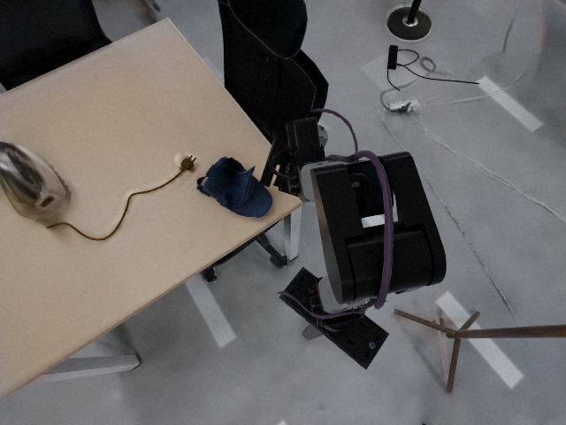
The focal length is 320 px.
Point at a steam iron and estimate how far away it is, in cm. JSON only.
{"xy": [29, 181], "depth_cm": 94.8}
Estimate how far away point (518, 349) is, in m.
1.494
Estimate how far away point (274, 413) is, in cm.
141.8
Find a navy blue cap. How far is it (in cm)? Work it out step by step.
Pixel: (255, 203)
Edge pixels: (208, 169), (272, 204)
Apparent span = √((272 − 208)² + (204 − 169)²) = 73 px
Real span ≈ 21.3 cm
Distance = focal length × real span / apparent span = 320 × 21.3 / 73 = 93.4 cm
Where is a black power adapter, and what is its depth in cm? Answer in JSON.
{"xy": [393, 60], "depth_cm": 215.0}
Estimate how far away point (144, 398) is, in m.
1.449
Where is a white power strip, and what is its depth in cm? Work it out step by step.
Pixel: (408, 106)
Edge pixels: (388, 107), (419, 105)
Apparent span = √((419 − 388)² + (107 − 105)²) = 31 px
Real span ≈ 19.0 cm
Distance = focal length × real span / apparent span = 320 × 19.0 / 31 = 196.1 cm
